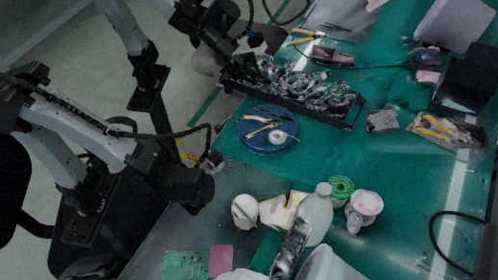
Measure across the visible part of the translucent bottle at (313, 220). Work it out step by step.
Physical span: about 7.7 cm
Opposite edges: (294, 213), (329, 226)
Apparent span = sqrt((329 - 294)^2 + (226 - 213)^2) = 37 px
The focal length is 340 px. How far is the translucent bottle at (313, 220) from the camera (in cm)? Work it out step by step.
Depth = focal length * physical span / apparent span = 340 * 7.7 / 37 = 70.8 cm
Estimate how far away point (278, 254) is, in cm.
68.5
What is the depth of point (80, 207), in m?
0.810
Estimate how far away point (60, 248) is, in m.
1.223
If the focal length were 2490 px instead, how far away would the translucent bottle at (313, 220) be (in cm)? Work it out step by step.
Depth = focal length * physical span / apparent span = 2490 * 7.7 / 37 = 518.2 cm
